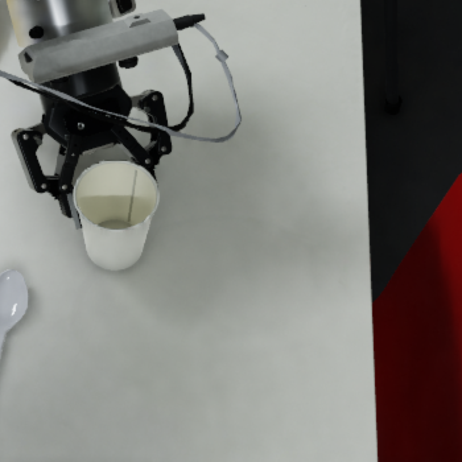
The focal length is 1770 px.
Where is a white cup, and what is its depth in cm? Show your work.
Pixel: (111, 214)
Edge pixels: (82, 223), (158, 203)
Size in the image = sqrt((158 - 82)**2 + (223 - 203)**2) = 79 px
Real size ~ 7.1 cm
Depth = focal length * real size / size in the image = 1770 * 7.1 / 79 = 159.1 cm
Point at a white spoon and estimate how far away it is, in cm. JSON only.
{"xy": [8, 283], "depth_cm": 162.3}
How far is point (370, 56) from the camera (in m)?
2.768
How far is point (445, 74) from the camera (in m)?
2.757
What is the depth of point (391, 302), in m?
1.905
